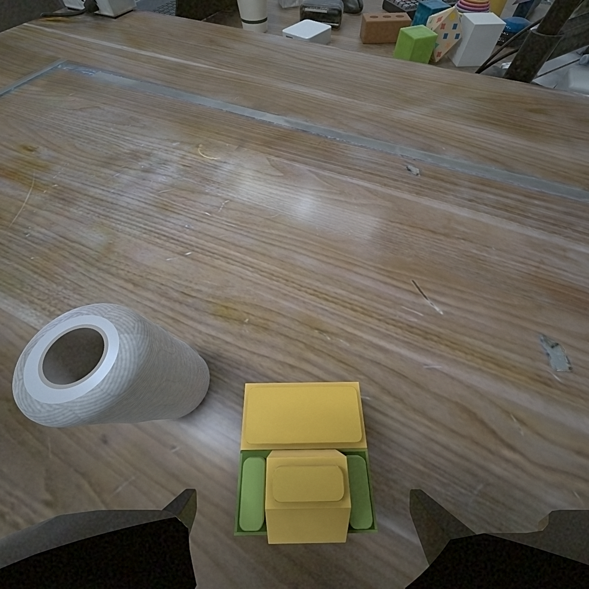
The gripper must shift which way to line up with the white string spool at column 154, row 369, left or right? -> Left.
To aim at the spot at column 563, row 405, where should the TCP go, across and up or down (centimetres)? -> 19.1 centimeters to the right, 0.0 centimeters up.
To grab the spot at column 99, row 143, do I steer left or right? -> Left.
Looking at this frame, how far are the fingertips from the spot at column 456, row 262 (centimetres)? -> ~23.3 centimeters.
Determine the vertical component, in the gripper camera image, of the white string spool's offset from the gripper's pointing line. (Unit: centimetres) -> 5.1 centimeters up.
